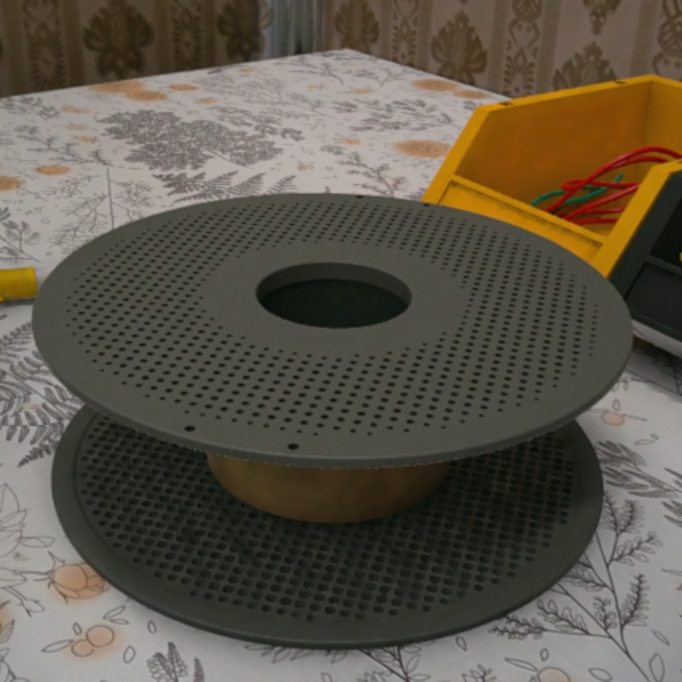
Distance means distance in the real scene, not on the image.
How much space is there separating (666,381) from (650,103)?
22.1 centimetres

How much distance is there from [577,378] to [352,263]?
0.344 feet

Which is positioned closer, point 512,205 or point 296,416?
point 296,416

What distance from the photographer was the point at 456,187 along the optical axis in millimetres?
526

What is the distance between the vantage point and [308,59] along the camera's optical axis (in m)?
0.958

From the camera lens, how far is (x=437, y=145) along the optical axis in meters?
0.737

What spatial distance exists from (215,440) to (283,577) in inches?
2.80

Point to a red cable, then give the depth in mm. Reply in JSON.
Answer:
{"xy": [588, 181], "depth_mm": 504}

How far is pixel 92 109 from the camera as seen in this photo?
2.588ft

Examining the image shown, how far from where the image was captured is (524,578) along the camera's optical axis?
32.6cm

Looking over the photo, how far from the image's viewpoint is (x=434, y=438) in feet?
0.915

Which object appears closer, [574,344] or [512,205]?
[574,344]

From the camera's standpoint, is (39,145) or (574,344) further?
(39,145)

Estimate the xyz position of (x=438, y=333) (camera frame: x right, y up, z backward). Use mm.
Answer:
(31, 2, -333)

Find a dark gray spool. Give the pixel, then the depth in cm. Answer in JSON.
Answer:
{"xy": [240, 472], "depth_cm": 35.2}

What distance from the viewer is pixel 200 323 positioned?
335mm

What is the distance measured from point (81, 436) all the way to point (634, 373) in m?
0.234

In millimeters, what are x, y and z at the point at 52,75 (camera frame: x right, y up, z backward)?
(-257, 237, -932)

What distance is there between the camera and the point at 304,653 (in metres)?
0.301
